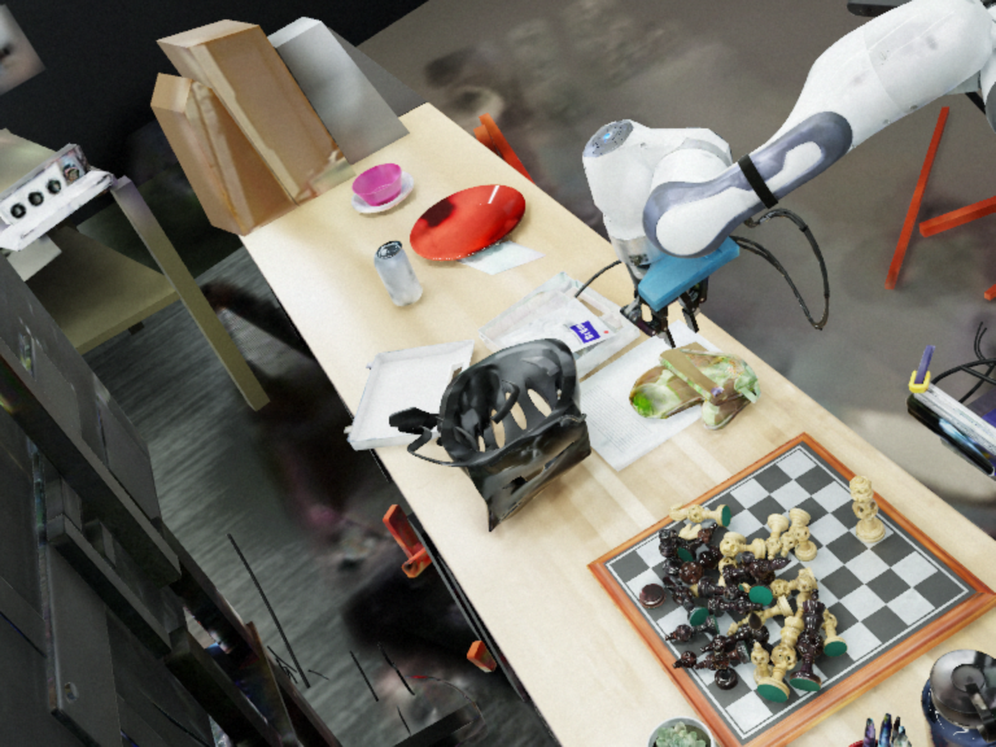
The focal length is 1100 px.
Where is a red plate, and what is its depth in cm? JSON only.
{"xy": [461, 231], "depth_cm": 233.6}
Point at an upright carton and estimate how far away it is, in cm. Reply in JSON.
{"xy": [267, 121], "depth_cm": 252.8}
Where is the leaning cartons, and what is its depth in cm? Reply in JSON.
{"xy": [232, 162], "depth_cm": 253.8}
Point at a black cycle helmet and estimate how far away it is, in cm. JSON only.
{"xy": [529, 361], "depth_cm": 175.4}
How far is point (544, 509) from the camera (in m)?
1.68
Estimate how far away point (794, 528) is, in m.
1.43
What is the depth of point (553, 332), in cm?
189.0
